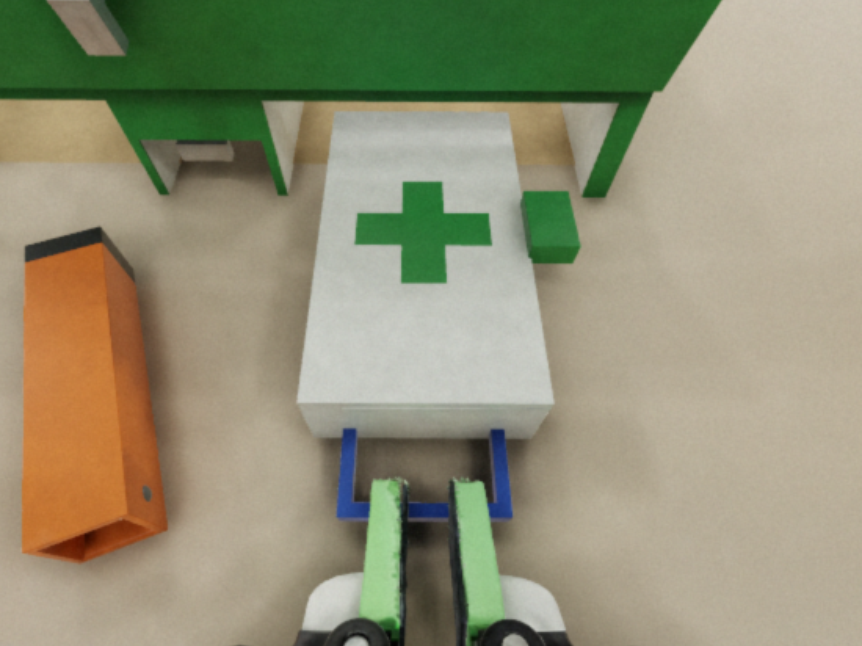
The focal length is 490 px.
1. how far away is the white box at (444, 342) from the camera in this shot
14.0 cm
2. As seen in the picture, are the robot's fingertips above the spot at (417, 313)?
no
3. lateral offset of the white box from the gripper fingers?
0.5 cm to the right
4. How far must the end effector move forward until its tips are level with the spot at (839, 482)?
1.6 cm
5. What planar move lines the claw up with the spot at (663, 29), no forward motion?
6.7 cm to the right / 11.7 cm up
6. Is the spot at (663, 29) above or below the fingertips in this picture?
above
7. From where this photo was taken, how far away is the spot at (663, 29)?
13.9 cm
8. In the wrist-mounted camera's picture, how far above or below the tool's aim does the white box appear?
3.7 cm up
